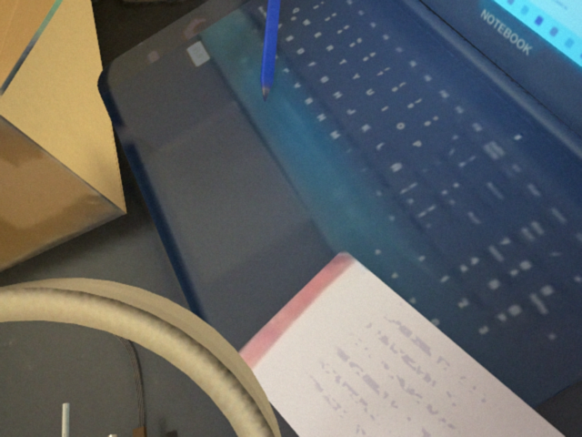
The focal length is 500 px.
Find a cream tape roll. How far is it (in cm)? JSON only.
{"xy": [242, 399], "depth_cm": 8.3}
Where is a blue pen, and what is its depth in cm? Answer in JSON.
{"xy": [275, 7], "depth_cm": 38.3}
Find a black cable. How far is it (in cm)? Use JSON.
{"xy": [134, 360], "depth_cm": 33.0}
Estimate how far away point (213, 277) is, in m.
0.306
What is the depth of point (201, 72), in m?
0.389
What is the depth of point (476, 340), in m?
0.247
